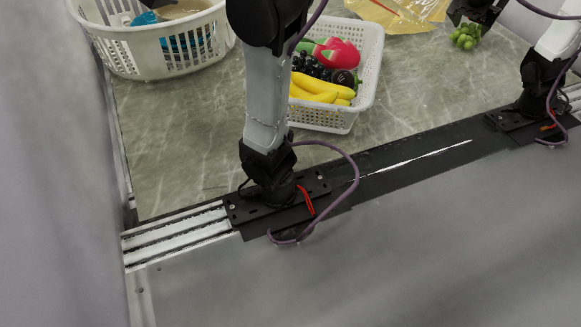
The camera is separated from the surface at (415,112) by 35.4 inches.
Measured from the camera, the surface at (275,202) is 27.2 inches away.
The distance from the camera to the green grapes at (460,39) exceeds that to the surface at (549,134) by 7.9 inches.
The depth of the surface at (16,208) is 13.7 inches.
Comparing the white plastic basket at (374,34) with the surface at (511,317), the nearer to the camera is the surface at (511,317).
